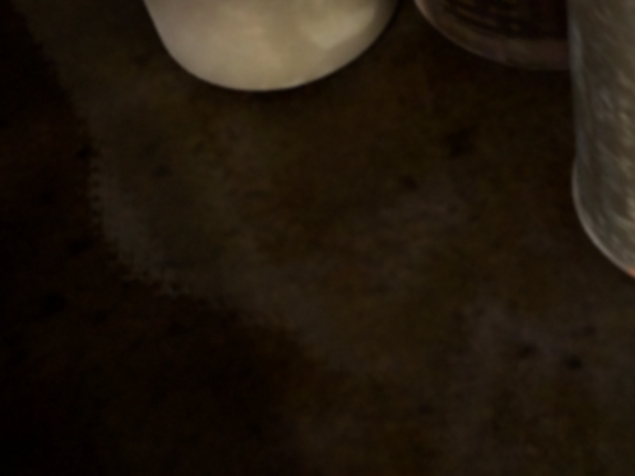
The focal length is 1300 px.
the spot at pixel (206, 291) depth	0.174 m.
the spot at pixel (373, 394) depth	0.161 m.
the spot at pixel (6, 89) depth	0.201 m.
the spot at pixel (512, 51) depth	0.178 m.
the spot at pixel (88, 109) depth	0.195 m.
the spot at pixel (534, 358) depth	0.159 m.
